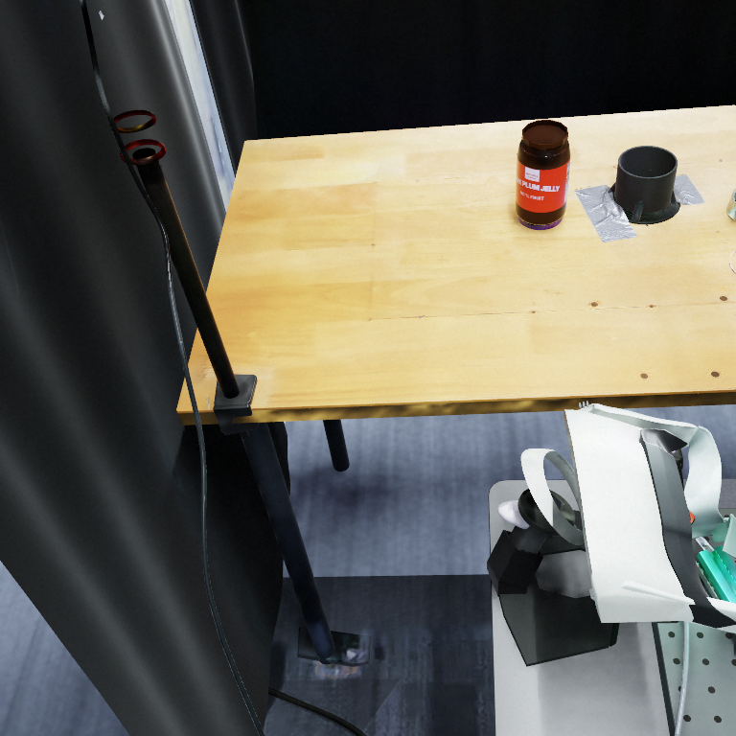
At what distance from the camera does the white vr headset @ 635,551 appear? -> approx. 62.4cm
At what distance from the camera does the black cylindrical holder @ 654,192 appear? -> approx. 114.6cm
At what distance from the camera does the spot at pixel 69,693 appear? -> approx. 169.6cm
